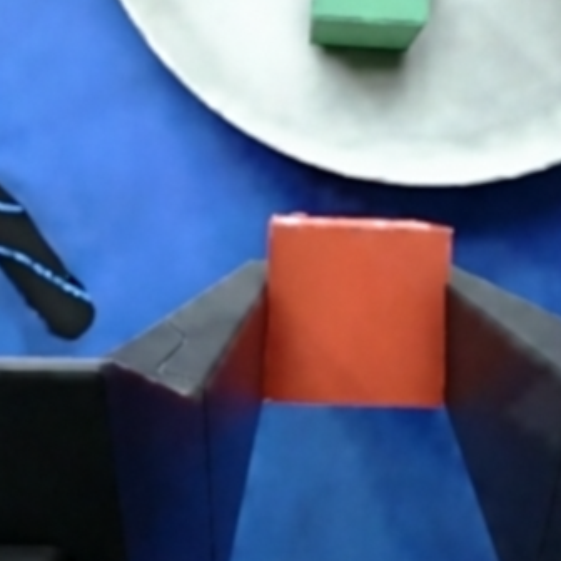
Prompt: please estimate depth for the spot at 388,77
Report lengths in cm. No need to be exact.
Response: 18 cm

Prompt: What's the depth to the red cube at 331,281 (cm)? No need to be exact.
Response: 9 cm

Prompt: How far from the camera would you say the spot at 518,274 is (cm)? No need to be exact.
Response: 19 cm

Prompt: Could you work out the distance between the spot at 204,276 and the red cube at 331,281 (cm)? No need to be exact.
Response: 10 cm

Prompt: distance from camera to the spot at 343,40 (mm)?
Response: 170 mm

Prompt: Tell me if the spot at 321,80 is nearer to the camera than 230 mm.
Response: Yes

